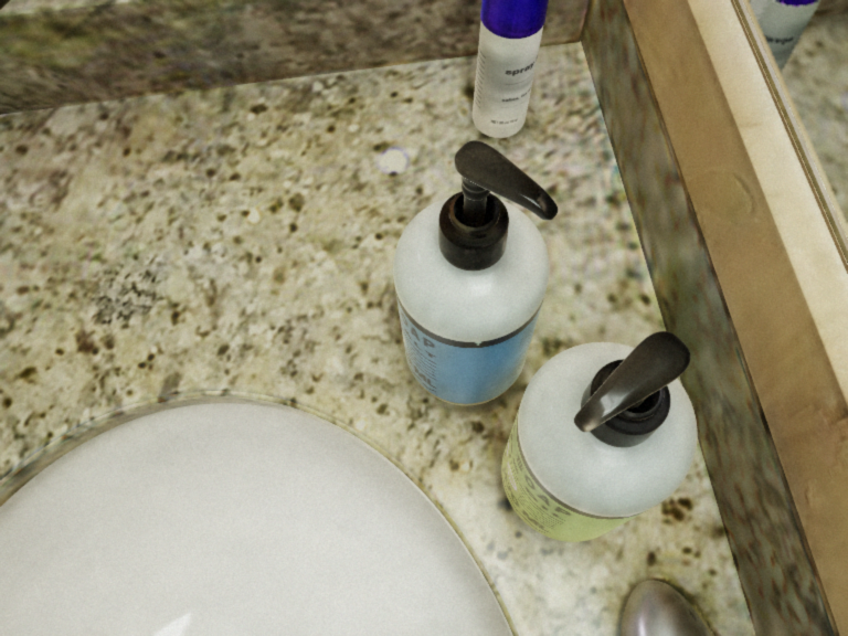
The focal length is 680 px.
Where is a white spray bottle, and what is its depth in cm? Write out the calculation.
Pixel: (508, 89)
Endpoints: (476, 78), (531, 83)
Span in pixels = √((531 - 476)² + (83 - 78)²) = 55 px
Physical span ≈ 3.4 cm
Depth = focal length × physical span / span in pixels = 680 × 3.4 / 55 = 42.0 cm
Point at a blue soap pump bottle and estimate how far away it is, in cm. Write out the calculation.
Pixel: (467, 316)
Endpoints: (397, 300), (542, 300)
Span in pixels = 542 - 397 = 145 px
Physical span ≈ 6.1 cm
Depth = focal length × physical span / span in pixels = 680 × 6.1 / 145 = 28.6 cm
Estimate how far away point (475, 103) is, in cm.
43.9
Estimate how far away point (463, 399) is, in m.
0.356
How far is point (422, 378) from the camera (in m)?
0.355
